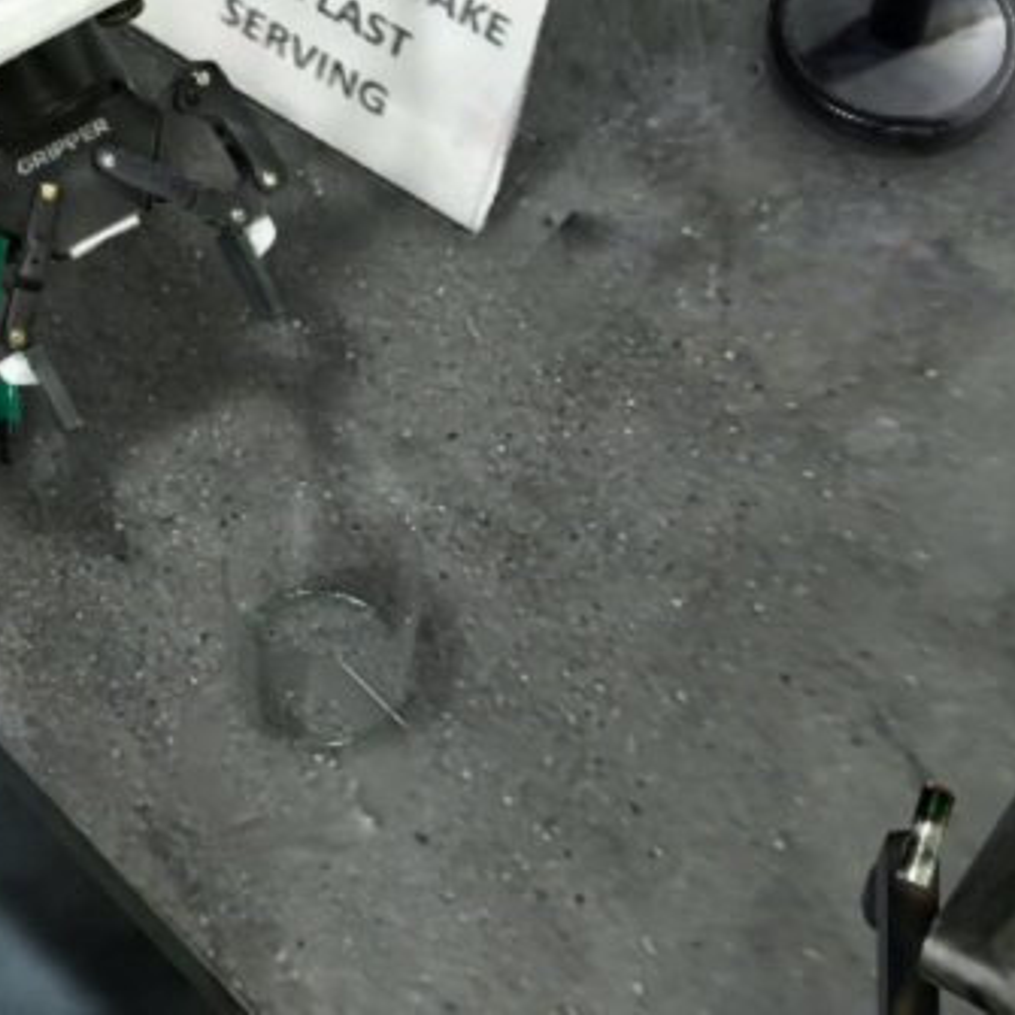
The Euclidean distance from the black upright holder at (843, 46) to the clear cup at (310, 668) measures 0.4 m.
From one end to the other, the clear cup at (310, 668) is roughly 0.1 m.
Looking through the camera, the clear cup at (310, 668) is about 1.5 m away.
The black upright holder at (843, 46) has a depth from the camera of 1.7 m.
